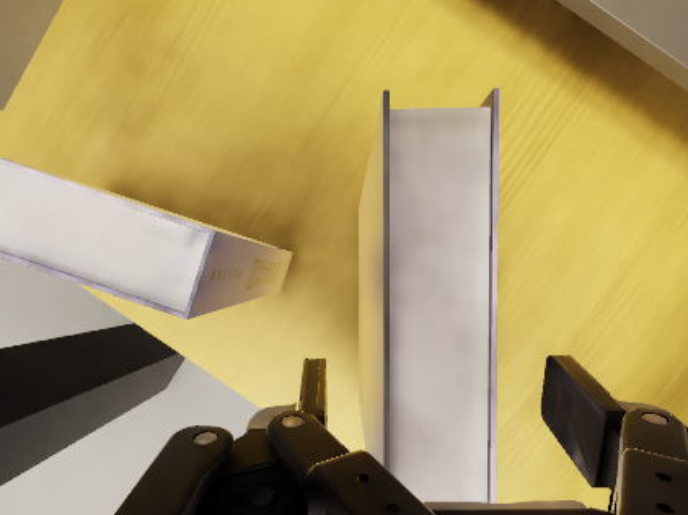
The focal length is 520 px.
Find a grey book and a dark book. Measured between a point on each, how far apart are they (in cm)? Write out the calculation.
Grey book: pixel (80, 240), depth ≈ 19.0 cm
Dark book: pixel (444, 447), depth ≈ 17.1 cm
Difference across the image ≈ 14.6 cm
Depth difference = 19.0 - 17.1 = 1.9 cm
Distance = √(difference across the image² + depth difference²) = √(14.6² + 1.9²) = 14.7 cm
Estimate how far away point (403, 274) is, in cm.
16.9
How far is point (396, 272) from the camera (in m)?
0.17
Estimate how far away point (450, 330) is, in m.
0.17
